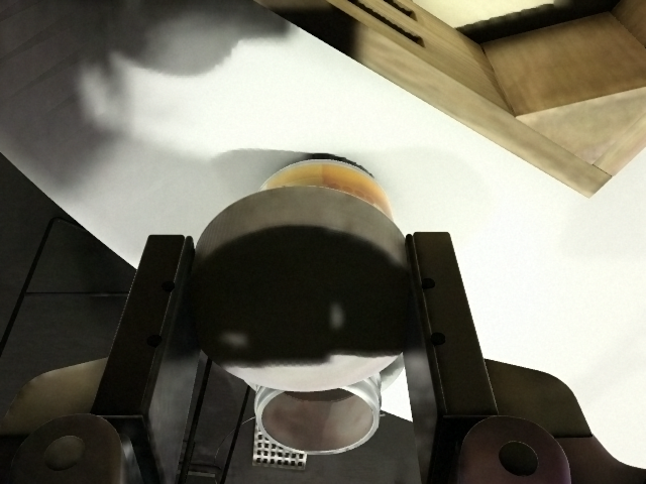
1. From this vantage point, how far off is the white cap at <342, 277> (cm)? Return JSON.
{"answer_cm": 10.1}
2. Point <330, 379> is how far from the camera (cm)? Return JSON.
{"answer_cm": 11.7}
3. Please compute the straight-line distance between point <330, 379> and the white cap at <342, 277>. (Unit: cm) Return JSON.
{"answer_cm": 2.5}
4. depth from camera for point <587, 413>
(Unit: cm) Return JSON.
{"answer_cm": 33.2}
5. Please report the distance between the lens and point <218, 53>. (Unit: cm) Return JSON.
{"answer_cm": 20.9}
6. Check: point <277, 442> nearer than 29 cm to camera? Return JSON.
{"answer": true}
